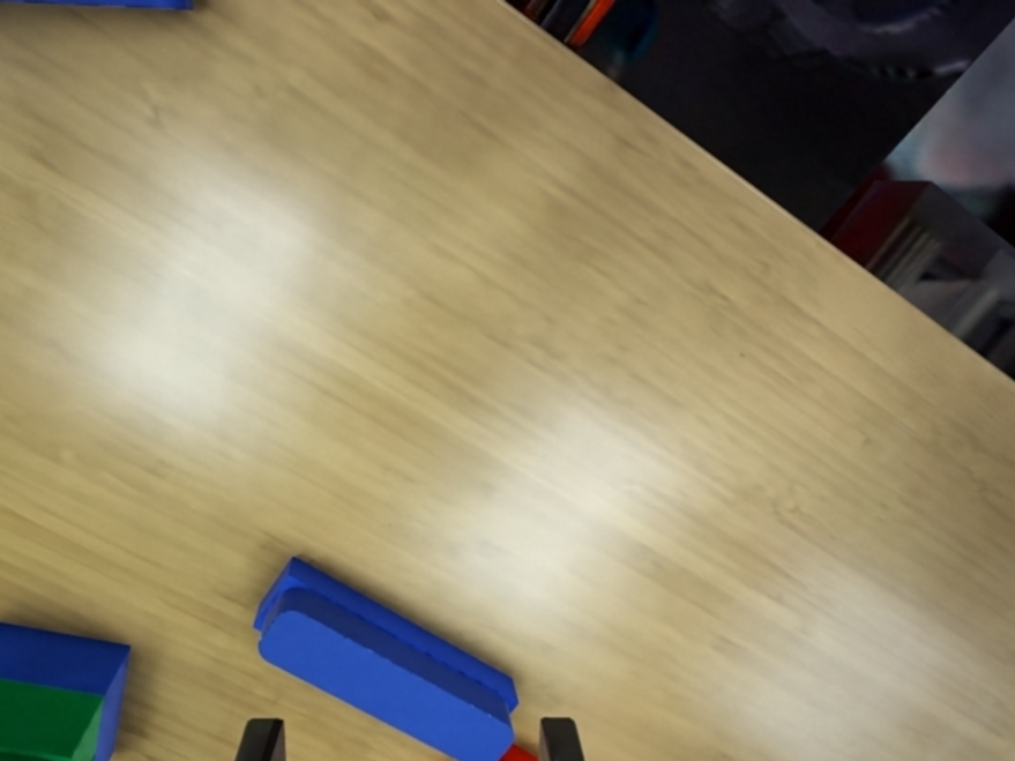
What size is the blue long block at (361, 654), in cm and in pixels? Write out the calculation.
Actual size ≈ 12.9 cm
Edge pixels: (263, 599), (513, 739)
Apparent size = √((513 − 263)² + (739 − 599)²) = 287 px
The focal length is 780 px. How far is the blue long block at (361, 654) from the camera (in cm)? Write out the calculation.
Depth = focal length × actual size ÷ apparent size = 780 × 12.9 ÷ 287 = 35.1 cm
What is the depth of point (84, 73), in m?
0.289
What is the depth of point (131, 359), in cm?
32.4
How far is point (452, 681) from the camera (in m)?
0.351
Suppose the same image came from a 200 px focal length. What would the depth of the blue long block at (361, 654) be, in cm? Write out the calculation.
Depth = focal length × actual size ÷ apparent size = 200 × 12.9 ÷ 287 = 9.0 cm
